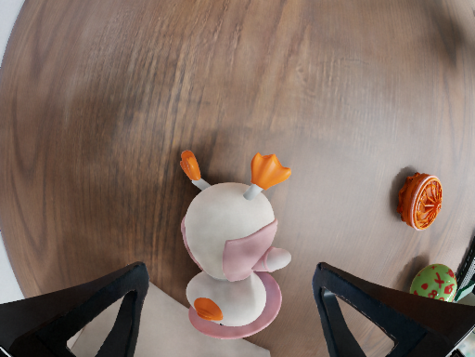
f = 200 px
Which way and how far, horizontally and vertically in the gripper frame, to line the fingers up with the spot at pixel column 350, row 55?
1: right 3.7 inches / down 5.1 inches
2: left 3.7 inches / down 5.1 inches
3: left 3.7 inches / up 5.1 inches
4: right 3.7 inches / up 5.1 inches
4
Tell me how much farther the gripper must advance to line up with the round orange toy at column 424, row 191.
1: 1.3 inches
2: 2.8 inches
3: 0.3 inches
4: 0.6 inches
1
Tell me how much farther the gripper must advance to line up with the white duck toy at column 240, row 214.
0.4 inches
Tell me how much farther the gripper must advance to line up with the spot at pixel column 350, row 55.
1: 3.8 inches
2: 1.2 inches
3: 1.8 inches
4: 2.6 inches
4
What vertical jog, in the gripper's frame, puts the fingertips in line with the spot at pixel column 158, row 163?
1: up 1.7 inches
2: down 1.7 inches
1
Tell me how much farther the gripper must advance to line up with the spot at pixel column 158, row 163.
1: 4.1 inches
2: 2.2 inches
2
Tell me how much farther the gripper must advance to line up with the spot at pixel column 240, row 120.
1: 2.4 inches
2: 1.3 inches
1
